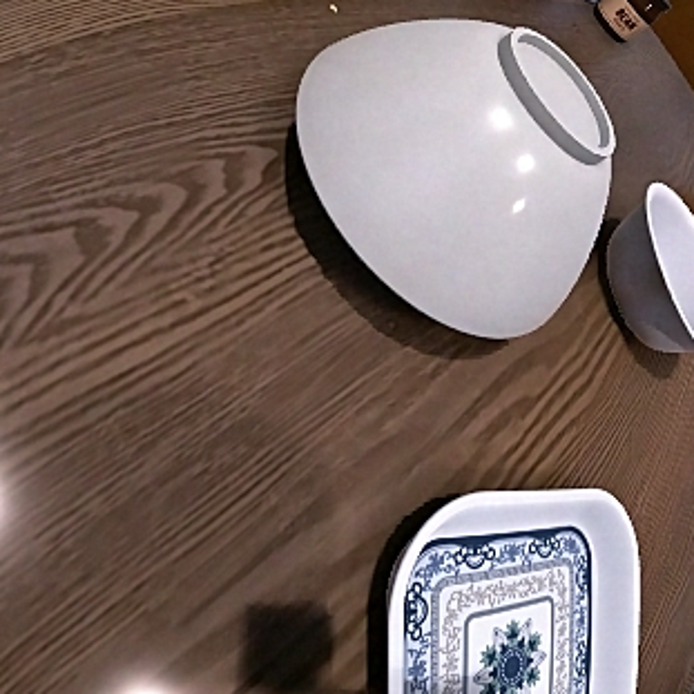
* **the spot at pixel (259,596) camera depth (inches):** 5.8
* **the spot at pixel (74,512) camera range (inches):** 5.0
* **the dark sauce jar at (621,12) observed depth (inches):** 18.9
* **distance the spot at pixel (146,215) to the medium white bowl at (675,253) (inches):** 13.5
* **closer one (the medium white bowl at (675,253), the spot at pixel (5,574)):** spot at pixel (5,574)
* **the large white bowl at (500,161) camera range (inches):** 5.6
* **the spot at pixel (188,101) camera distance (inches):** 7.2
